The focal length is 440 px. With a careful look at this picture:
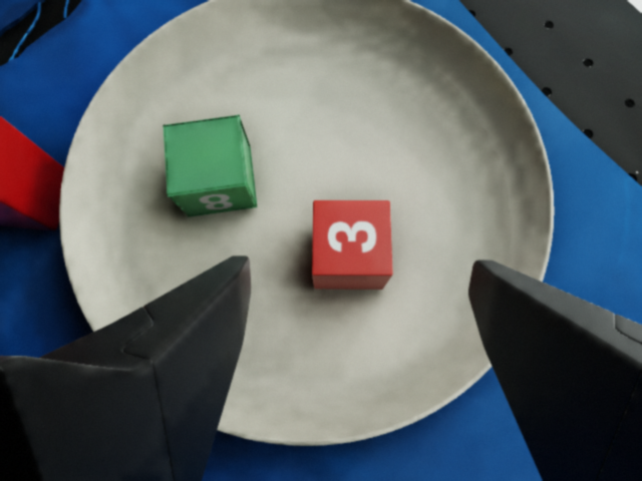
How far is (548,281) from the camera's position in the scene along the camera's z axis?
193 millimetres

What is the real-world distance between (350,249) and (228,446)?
0.307 ft

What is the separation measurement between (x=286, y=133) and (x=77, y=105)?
105mm

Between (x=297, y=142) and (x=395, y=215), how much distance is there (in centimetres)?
5.8

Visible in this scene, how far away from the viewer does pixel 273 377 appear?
0.586 feet

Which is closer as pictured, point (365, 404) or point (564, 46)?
point (365, 404)

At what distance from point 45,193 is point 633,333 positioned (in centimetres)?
21.0

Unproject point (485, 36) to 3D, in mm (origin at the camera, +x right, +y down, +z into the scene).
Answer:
(85, -106, 227)

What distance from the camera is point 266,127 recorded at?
0.209 meters

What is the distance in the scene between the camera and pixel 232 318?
90mm

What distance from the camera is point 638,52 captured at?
227 mm

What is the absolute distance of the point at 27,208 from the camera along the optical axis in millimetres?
179

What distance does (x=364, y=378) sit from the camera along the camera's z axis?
7.00 inches

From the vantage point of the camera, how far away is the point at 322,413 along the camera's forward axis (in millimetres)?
167

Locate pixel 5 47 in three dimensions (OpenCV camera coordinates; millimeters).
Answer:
(-164, -100, 227)

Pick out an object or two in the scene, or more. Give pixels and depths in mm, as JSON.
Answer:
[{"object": "red cube", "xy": [348, 232], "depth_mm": 165}, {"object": "green cube", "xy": [223, 148], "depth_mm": 177}]

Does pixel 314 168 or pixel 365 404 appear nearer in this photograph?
pixel 365 404

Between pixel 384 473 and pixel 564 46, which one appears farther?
pixel 564 46
